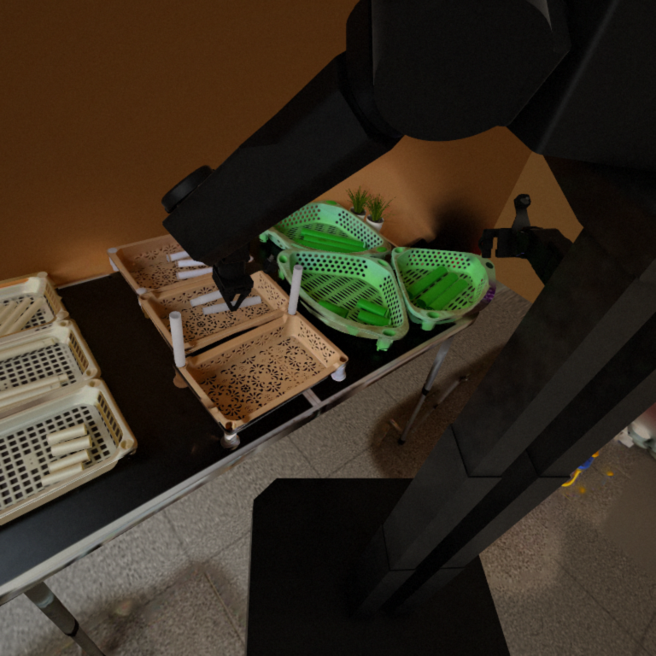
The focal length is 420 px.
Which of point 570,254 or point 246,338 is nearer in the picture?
point 570,254

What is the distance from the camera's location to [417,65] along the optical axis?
0.285 meters

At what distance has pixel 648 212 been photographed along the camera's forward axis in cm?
27.9

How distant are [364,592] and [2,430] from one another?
0.738 m

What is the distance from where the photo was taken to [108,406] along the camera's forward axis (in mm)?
716

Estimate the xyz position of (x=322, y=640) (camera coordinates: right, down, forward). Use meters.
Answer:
(-0.012, 0.696, 0.934)

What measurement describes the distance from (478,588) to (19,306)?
125.9cm

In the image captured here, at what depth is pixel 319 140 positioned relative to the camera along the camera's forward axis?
1.201 feet

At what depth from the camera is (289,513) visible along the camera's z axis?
3.673ft

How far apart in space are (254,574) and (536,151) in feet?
3.451

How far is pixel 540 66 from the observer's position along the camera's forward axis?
28.5 centimetres

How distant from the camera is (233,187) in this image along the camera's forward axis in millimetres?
449

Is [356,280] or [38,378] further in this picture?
[356,280]

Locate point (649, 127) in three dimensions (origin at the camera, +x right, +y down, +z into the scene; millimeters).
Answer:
(239, -149, 311)

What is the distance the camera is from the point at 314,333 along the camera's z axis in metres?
0.905

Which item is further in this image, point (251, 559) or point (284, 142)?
point (251, 559)

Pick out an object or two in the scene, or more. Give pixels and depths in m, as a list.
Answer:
- potted plant [372, 219]: 1.303 m
- cream basket tray [38, 366]: 0.788 m
- beige tray [235, 381]: 0.842 m
- short cream tube [85, 456]: 0.664 m

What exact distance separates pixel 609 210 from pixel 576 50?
0.112 meters
